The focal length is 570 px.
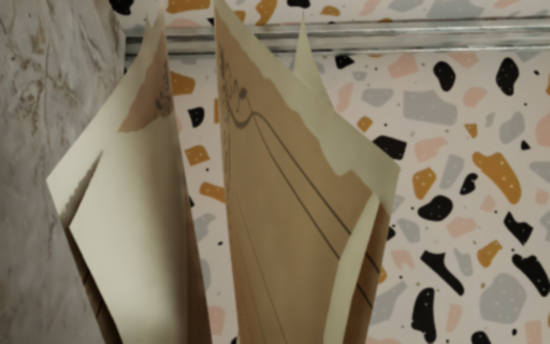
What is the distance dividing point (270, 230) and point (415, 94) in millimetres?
672

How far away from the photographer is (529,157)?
71.0cm

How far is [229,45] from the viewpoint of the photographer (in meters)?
0.11

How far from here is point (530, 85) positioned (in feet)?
2.40

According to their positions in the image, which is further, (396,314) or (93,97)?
(396,314)

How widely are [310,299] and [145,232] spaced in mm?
22

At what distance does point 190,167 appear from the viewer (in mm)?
694

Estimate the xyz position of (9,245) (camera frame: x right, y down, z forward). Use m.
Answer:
(-0.168, 0.047, 0.361)

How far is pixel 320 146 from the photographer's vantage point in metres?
0.06

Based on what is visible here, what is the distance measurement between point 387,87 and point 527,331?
0.34 meters

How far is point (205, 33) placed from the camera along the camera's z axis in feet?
2.32

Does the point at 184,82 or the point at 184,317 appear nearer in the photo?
the point at 184,317

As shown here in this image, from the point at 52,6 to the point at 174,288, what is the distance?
1.361 ft

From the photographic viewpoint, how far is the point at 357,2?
2.211ft

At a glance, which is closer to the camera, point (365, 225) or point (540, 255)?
point (365, 225)

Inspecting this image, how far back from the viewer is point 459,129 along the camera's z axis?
71.6 cm

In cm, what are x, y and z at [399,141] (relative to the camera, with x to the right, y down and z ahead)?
(15.4, -3.8, 71.0)
